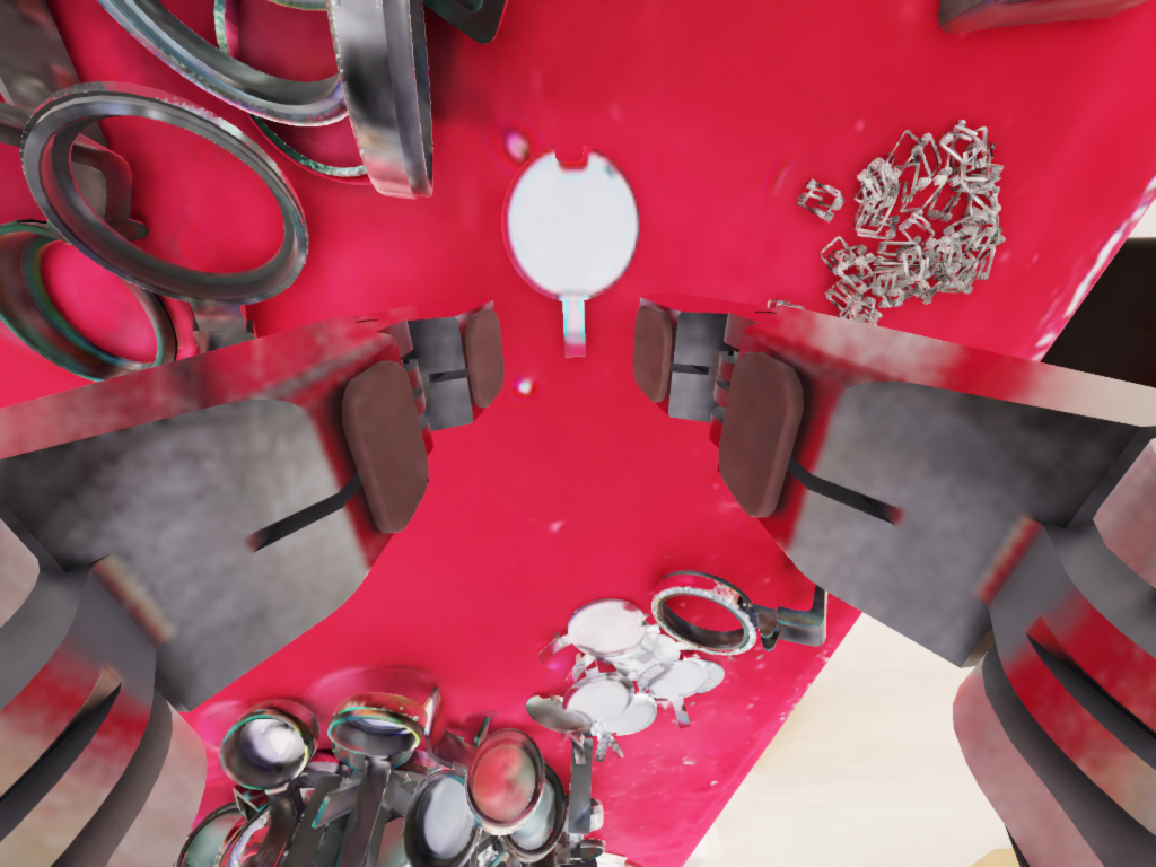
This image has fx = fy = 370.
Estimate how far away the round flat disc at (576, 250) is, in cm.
16.2
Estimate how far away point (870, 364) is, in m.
0.051
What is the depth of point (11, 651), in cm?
2.8
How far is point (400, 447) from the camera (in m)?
0.069
